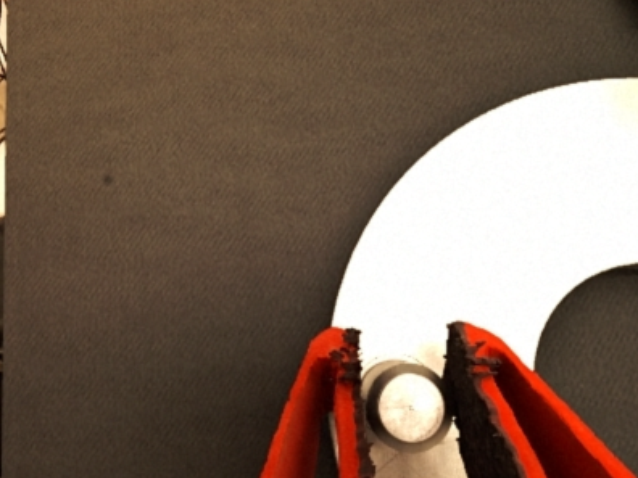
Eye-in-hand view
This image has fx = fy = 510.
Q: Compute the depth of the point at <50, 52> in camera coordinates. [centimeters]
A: 13.9 cm
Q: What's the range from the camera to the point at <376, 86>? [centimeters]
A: 13.2 cm
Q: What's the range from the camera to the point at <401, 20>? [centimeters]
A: 13.6 cm
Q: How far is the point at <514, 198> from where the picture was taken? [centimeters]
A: 11.6 cm
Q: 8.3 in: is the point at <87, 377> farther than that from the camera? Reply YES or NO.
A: NO
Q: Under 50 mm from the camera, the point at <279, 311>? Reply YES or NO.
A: NO
